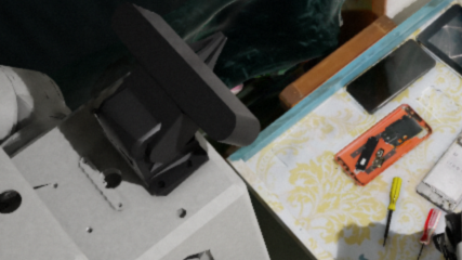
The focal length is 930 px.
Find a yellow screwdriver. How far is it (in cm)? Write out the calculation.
Location: (395, 193)
Edge pixels: (384, 246), (398, 176)
Apparent size = sqrt((398 - 384)^2 + (246 - 176)^2) = 71 px
Physical size: about 12.4 cm
Distance = focal length * physical size / apparent size = 930 * 12.4 / 71 = 162.4 cm
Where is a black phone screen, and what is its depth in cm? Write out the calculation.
Location: (395, 78)
Edge pixels: (357, 102), (425, 50)
Apparent size = sqrt((425 - 357)^2 + (102 - 50)^2) = 86 px
Physical size: about 16.5 cm
Distance = focal length * physical size / apparent size = 930 * 16.5 / 86 = 178.4 cm
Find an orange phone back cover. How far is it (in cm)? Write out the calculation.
Location: (346, 153)
Edge pixels: (347, 172), (419, 116)
Apparent size = sqrt((419 - 347)^2 + (172 - 116)^2) = 91 px
Physical size: about 16.7 cm
Distance = focal length * physical size / apparent size = 930 * 16.7 / 91 = 170.7 cm
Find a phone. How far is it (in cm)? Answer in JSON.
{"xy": [448, 192], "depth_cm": 157.9}
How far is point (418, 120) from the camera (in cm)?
165.5
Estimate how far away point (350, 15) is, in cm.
189.1
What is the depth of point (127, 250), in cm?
84.7
